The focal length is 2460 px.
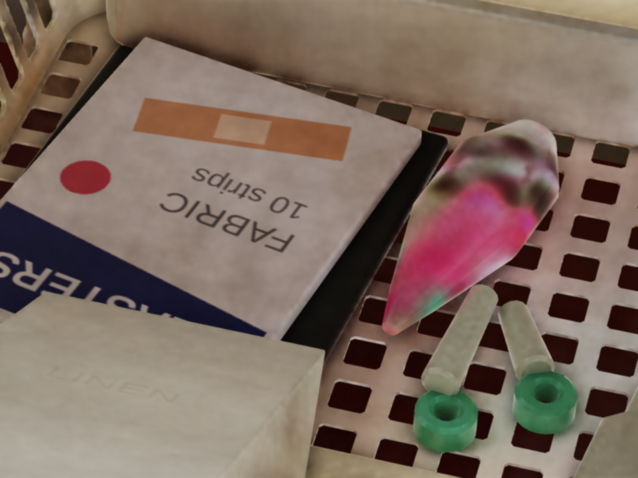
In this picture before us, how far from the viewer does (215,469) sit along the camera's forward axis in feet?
1.407

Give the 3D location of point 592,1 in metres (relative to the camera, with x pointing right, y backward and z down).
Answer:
(0.046, -0.413, -0.040)

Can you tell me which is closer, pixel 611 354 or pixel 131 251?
pixel 131 251

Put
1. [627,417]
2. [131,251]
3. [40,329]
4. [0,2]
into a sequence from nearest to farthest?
[40,329] < [627,417] < [131,251] < [0,2]

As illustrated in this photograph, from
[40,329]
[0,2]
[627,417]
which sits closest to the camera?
[40,329]

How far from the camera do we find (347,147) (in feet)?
1.959

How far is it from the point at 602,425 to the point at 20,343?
0.434 ft

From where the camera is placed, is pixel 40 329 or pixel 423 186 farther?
pixel 423 186

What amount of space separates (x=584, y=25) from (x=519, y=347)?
0.300 ft

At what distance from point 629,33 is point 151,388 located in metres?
0.183

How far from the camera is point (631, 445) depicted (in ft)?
1.731

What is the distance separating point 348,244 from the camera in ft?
1.897

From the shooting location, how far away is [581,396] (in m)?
0.552

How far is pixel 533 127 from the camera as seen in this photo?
1.949ft

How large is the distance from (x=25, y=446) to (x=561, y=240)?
200 mm

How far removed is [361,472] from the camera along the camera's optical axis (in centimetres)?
51.7

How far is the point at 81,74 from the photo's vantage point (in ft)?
2.066

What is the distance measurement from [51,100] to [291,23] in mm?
64

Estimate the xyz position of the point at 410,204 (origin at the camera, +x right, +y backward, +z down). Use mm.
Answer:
(22, -592, -8)

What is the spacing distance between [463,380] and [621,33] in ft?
0.324

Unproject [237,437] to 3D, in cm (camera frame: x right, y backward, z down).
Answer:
(-1.5, -44.7, 3.6)

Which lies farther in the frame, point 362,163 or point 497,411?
point 362,163

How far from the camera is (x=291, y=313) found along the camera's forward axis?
556mm
